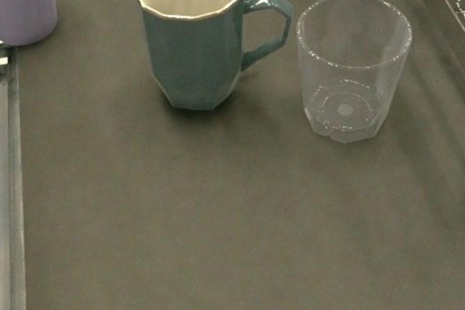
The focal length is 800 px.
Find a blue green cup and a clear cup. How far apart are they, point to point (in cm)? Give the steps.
Blue green cup: pixel (207, 6), depth: about 66.3 cm
Clear cup: pixel (351, 32), depth: about 63.8 cm
Gap in the image plane: about 11.8 cm
Depth gap = 66.3 - 63.8 = 2.5 cm
Total distance = sqrt(gap in the image plane^2 + depth gap^2) = sqrt(11.8^2 + 2.5^2) = 12.1 cm
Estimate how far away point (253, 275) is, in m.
0.555
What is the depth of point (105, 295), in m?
0.550
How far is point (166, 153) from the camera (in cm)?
63.4
